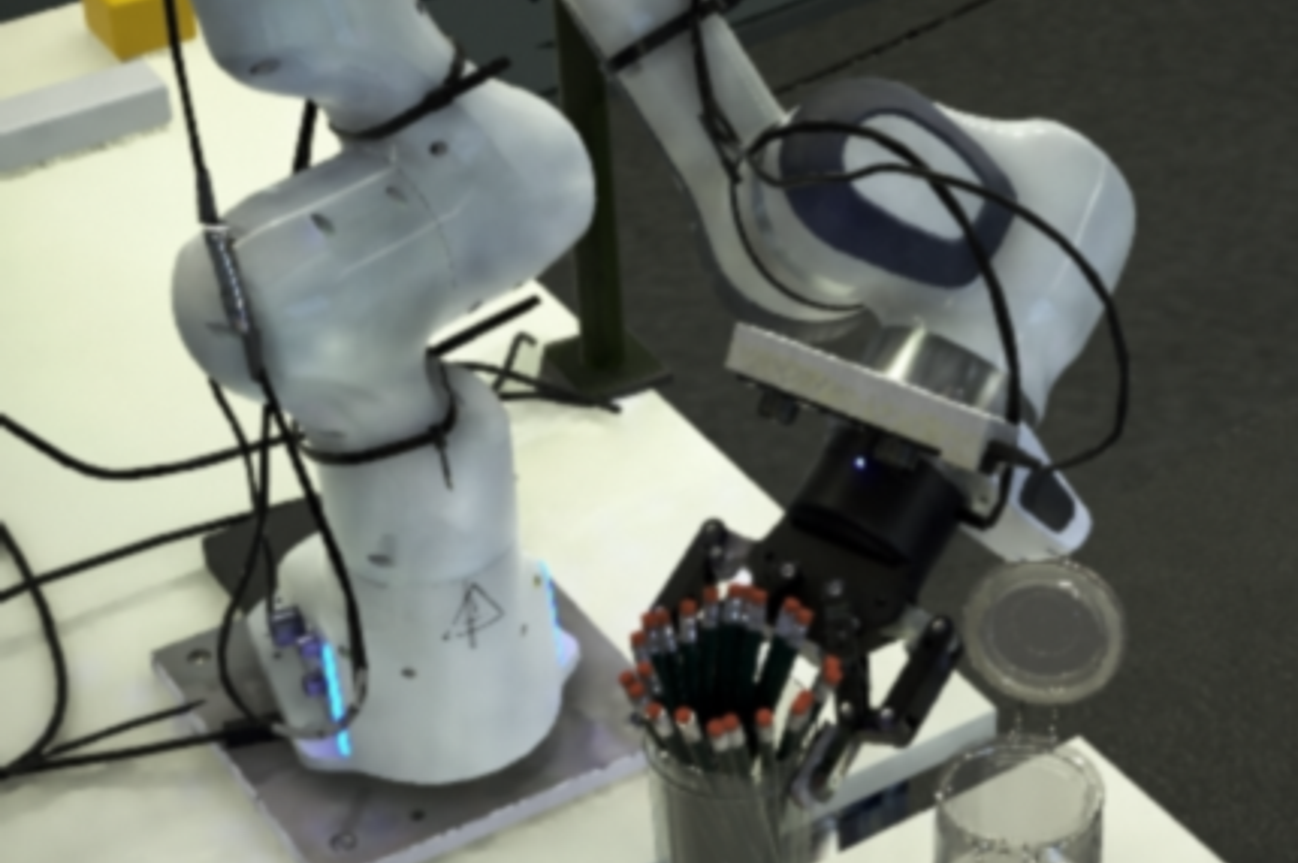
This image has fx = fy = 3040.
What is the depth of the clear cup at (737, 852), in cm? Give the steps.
True size ~ 7.0 cm
Opposite edges: (658, 857), (811, 849)
Apparent size = sqrt((811 - 658)**2 + (857 - 849)**2) = 153 px
Depth = focal length * true size / apparent size = 3040 * 7.0 / 153 = 139.1 cm
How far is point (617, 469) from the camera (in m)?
2.09
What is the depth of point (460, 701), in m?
1.77
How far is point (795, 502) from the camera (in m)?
1.40
